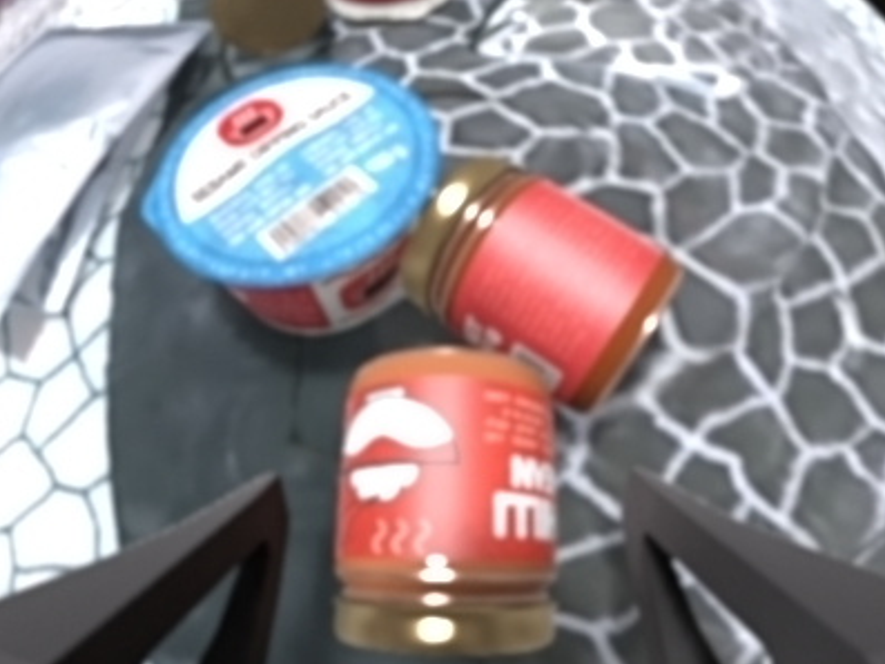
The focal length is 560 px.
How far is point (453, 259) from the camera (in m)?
0.14
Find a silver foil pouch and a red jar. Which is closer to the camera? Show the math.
Silver foil pouch: pixel (5, 192), depth ≈ 16.5 cm
Red jar: pixel (513, 284), depth ≈ 12.7 cm
Depths: 12.7 < 16.5
Answer: red jar
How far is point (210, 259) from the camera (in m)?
0.13
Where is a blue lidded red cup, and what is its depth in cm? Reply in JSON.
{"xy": [342, 208], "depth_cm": 13.4}
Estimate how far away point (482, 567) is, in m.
0.09
